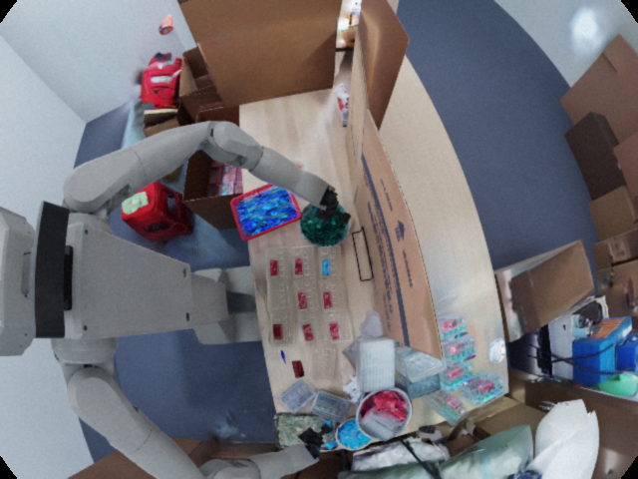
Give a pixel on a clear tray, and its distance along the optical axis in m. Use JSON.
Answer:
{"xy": [305, 256], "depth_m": 1.248}

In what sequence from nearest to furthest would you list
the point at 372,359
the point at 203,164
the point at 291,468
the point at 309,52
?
the point at 291,468, the point at 372,359, the point at 309,52, the point at 203,164

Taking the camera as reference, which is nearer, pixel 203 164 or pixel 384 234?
pixel 384 234

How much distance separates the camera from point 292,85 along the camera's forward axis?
1.414 meters

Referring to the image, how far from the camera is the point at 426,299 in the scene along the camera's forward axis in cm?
53.0

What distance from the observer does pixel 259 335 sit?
5.267 ft

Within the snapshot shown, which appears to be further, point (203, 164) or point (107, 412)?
point (203, 164)

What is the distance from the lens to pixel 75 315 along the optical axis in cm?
26.2

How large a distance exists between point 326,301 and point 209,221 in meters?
1.129

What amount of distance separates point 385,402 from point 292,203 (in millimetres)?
997

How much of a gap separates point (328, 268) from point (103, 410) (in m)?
1.040

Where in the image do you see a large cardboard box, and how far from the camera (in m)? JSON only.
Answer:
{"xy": [373, 209], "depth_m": 0.899}

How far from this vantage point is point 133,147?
0.494 metres

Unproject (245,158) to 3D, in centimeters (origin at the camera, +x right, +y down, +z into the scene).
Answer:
(-22.2, -24.6, 75.8)

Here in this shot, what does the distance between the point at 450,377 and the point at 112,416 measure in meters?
1.163

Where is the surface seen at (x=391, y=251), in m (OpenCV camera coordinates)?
(0.215, 0.037, 0.770)

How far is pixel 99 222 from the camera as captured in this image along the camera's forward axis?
0.410 metres

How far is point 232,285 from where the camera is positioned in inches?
66.32

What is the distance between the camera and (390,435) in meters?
0.809
